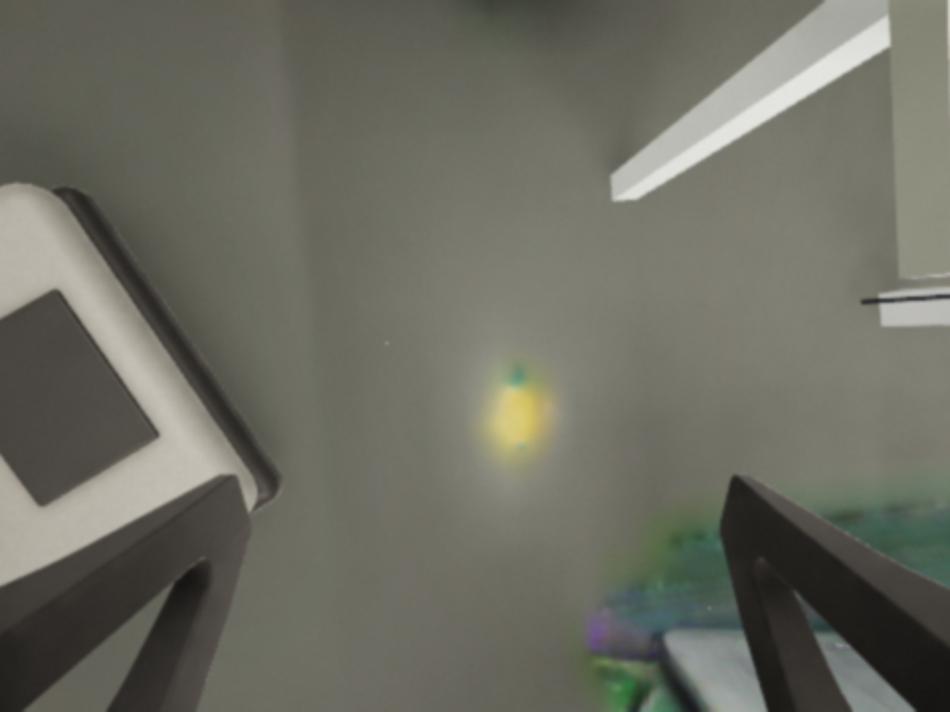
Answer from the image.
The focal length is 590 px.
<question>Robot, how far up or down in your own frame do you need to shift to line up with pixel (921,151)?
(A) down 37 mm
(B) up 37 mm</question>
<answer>B</answer>
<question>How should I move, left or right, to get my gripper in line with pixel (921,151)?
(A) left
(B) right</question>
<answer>B</answer>
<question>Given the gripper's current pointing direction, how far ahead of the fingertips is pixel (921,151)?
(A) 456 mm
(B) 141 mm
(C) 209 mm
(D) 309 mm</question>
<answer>B</answer>
